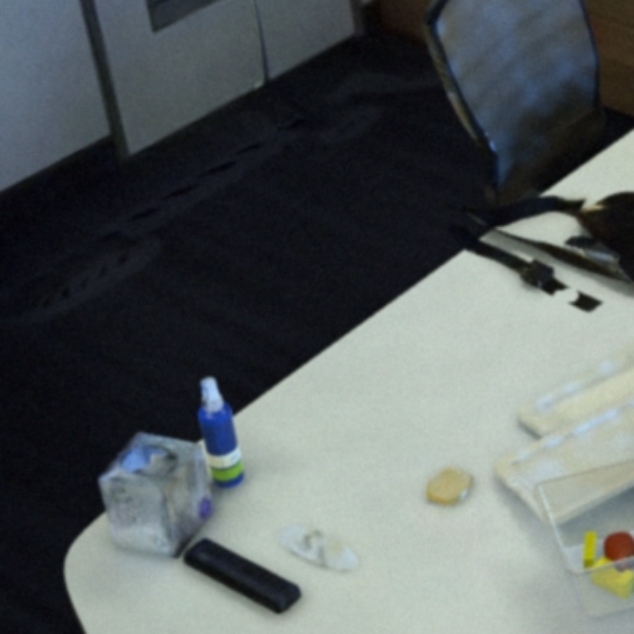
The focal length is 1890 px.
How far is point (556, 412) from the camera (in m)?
3.02
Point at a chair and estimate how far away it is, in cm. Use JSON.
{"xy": [479, 19], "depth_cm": 391.4}
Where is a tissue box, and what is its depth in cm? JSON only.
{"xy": [166, 498], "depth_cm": 276.0}
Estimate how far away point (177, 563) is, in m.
2.81
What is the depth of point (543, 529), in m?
2.81
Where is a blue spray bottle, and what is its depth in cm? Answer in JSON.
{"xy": [224, 444], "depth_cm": 290.6}
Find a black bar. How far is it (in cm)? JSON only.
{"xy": [266, 591], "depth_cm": 270.8}
